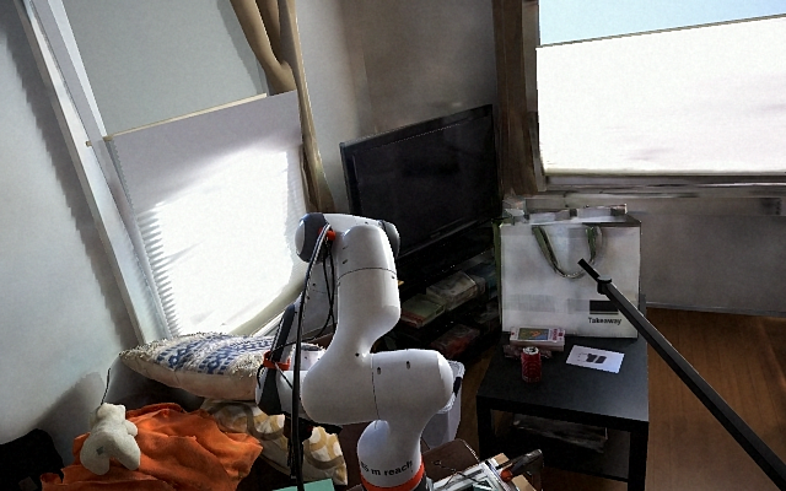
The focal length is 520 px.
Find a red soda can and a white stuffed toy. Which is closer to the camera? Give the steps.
Red soda can: at (528, 356), depth ≈ 184.3 cm
White stuffed toy: at (106, 444), depth ≈ 109.3 cm
Depths: 109.3 < 184.3
Answer: white stuffed toy
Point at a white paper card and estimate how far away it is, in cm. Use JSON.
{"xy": [607, 359], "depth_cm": 195.7}
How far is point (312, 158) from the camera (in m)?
2.465
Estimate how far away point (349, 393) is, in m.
0.829
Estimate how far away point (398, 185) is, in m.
2.587
